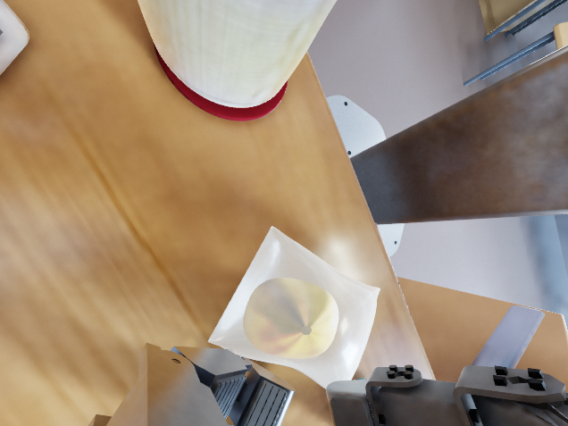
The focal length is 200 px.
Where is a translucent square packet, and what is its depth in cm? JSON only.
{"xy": [327, 311], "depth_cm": 11.1}
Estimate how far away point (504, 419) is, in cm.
6.6
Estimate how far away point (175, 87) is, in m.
0.119
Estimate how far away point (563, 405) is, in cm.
6.1
